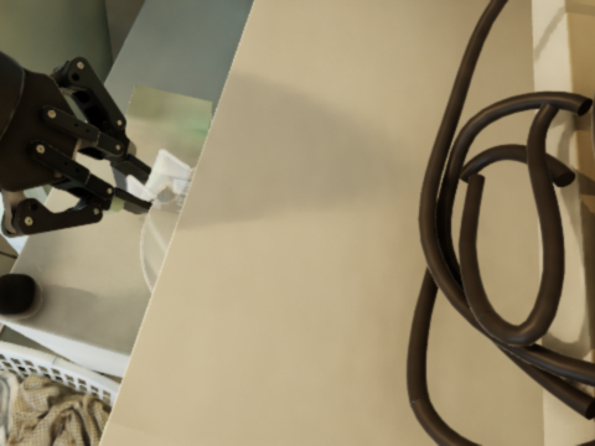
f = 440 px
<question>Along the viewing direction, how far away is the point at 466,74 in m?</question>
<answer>About 0.21 m</answer>
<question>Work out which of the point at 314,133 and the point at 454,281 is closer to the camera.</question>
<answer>The point at 454,281</answer>
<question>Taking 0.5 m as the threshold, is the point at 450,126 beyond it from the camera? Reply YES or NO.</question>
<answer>NO</answer>
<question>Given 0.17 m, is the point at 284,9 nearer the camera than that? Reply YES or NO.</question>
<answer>NO</answer>
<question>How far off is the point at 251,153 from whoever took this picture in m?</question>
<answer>About 0.25 m</answer>
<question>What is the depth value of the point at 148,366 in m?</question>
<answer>About 0.20 m</answer>
